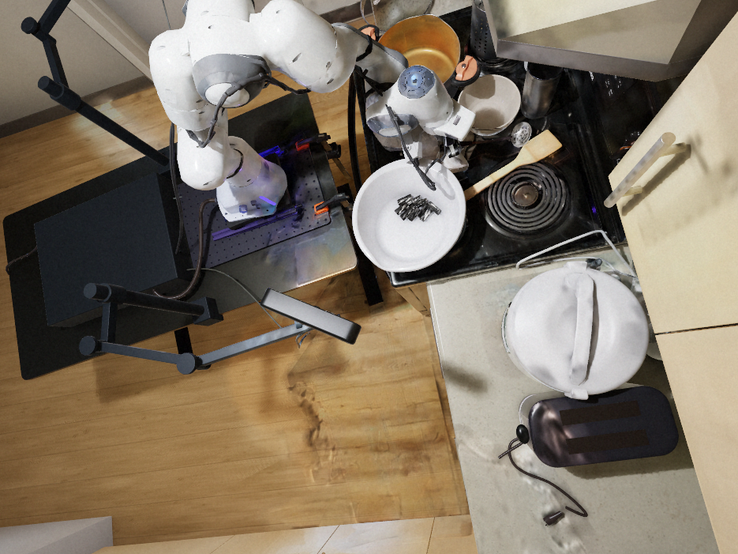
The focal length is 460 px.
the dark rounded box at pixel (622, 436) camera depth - 95.1 cm.
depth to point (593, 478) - 111.8 cm.
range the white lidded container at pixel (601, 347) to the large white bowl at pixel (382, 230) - 59.9 cm.
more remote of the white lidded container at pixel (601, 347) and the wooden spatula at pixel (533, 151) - The wooden spatula.
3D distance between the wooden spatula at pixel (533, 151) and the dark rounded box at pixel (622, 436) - 70.1 cm.
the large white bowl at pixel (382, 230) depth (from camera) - 126.2 cm.
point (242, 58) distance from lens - 69.2 cm.
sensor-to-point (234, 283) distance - 138.4 cm.
